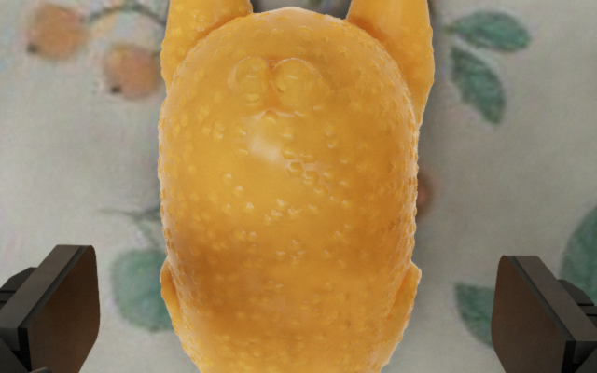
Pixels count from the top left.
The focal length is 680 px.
### I want to know how far the spot at pixel (569, 53) is from the camera. In millimeters, please.
195

### At what distance from the camera does the spot at pixel (280, 214) appear, in millimeters?
141

### From the camera, how far is the spot at pixel (520, 217), in millimeters?
209

### Could you tell me how far apart the spot at pixel (520, 217) and the spot at pixel (94, 297) really are, in millimeters?
129

### I'm trying to tell which is farther from the camera, the spot at pixel (48, 2) or the spot at pixel (94, 297).
spot at pixel (48, 2)

